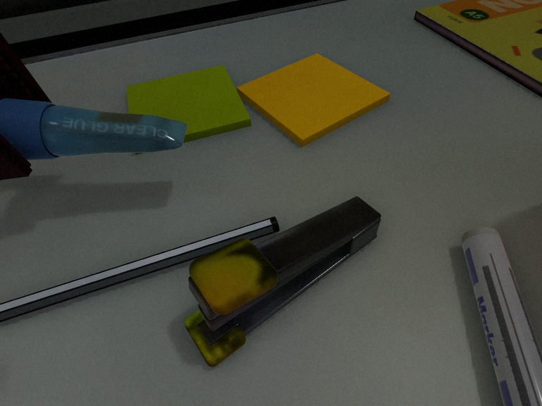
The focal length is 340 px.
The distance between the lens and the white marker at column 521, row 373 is 107 millimetres.
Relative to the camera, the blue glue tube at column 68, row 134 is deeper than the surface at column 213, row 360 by 24 millimetres.
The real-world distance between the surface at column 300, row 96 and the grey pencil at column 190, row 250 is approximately 133 millimetres.
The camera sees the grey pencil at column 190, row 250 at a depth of 153 millimetres.
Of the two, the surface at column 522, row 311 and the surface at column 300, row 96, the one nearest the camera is the surface at column 522, row 311.
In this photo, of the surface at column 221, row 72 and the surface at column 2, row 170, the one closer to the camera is the surface at column 2, row 170.
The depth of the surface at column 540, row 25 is 270 millimetres.
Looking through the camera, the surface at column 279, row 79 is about 246 millimetres away.
